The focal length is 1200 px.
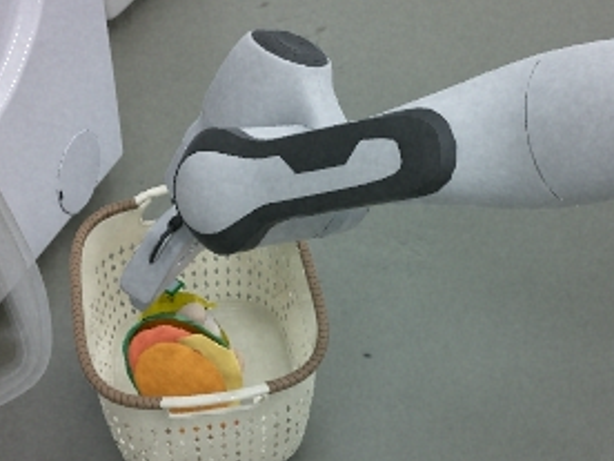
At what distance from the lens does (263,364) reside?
4.175 feet

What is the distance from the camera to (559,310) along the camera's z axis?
133.0cm

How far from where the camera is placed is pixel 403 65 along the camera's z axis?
5.702ft

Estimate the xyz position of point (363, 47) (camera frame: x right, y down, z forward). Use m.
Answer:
(0.084, -0.268, 1.778)

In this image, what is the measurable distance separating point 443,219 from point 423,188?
63.9 centimetres

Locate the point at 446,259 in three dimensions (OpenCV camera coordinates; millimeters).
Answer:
(164, 34, 1403)

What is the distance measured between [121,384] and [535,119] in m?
0.620

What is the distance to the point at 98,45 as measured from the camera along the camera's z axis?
1389 mm

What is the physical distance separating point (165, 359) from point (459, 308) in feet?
1.242

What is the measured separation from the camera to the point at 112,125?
1.465 m

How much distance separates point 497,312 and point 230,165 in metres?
0.518

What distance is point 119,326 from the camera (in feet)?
4.260

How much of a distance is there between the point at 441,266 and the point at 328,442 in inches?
11.78

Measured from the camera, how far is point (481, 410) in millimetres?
1216

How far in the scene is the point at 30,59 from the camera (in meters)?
1.255

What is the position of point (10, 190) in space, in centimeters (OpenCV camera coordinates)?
(-31.1, -4.1, 127.1)

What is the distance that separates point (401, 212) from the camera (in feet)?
4.836
